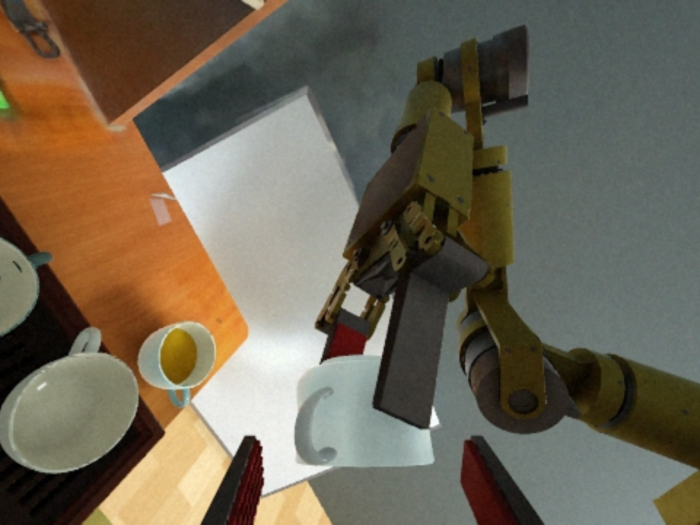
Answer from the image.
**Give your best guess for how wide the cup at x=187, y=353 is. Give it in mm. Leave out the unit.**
67

